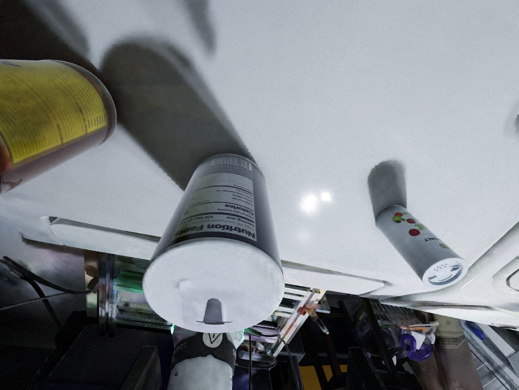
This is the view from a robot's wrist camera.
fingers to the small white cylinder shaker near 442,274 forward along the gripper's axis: 9.5 cm.
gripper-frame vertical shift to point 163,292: Up: 0.9 cm.
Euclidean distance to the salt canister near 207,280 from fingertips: 3.9 cm.
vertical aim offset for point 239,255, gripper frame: Up: 3.6 cm.
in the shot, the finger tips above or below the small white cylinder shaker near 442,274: Below.
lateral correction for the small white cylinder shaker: Right.
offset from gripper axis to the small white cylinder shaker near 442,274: Right: 17.7 cm, then down: 2.7 cm.
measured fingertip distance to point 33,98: 17.8 cm.
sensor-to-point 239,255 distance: 12.2 cm.
